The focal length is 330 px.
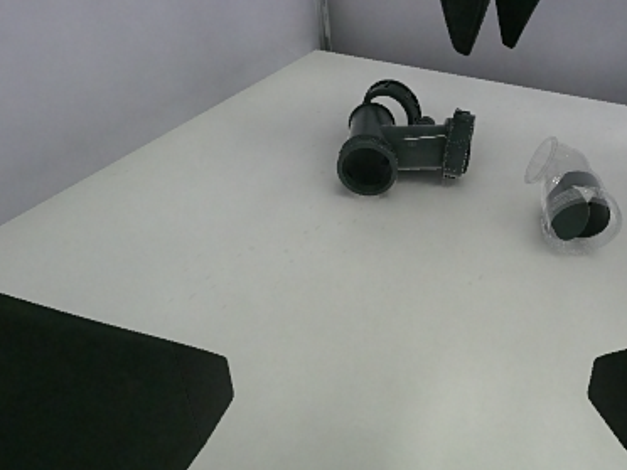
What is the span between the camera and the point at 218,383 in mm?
80

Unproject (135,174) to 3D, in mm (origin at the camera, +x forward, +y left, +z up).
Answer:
(412, 171, 60)

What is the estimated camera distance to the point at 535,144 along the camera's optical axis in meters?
0.365

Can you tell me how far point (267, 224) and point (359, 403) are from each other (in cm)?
18.4

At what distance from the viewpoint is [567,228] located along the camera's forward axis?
0.230 metres

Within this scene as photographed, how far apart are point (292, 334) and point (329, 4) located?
0.645m

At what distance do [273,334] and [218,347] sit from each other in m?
0.036

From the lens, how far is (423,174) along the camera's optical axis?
1.145 ft

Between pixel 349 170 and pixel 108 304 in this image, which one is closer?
pixel 108 304

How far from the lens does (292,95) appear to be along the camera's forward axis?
1.724ft

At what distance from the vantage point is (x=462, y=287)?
0.778 ft

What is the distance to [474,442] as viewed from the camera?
0.533 ft

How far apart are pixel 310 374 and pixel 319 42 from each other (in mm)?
635

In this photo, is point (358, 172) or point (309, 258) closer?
point (309, 258)

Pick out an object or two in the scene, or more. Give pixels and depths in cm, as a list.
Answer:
- union nut (464, 125): 29.4 cm

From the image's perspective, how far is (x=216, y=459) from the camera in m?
0.190

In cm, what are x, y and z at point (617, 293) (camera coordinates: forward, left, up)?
(20.5, -23.9, -4.5)

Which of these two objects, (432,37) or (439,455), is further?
(432,37)
